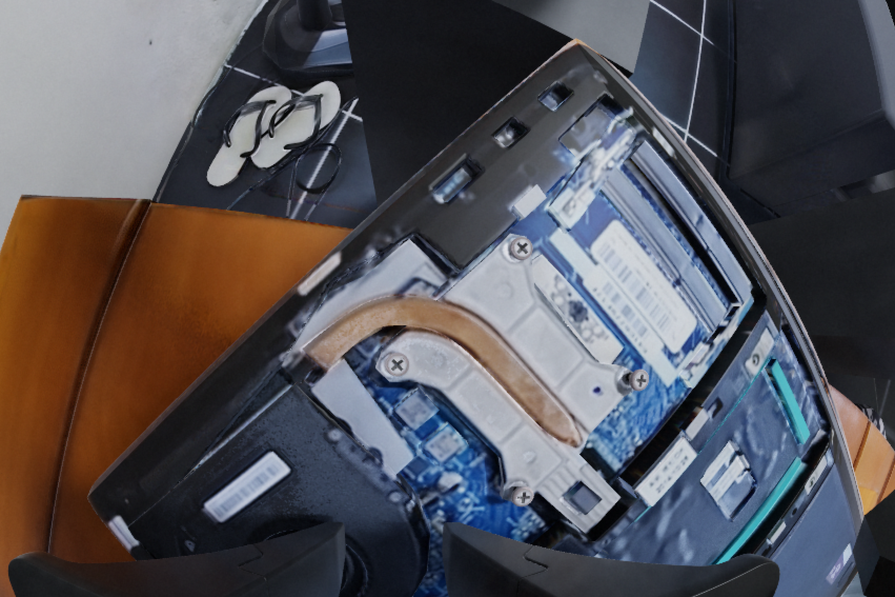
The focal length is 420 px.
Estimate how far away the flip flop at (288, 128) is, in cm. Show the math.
Actual span ≈ 23.4 cm
Endpoints: (257, 149), (340, 96)
Span in pixels = √((340 − 257)² + (149 − 96)²) = 98 px
Depth = focal length × actual span ÷ span in pixels = 420 × 23.4 ÷ 98 = 100.3 cm
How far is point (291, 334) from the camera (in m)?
0.109
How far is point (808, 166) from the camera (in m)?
0.659
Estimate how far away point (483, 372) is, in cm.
10.6
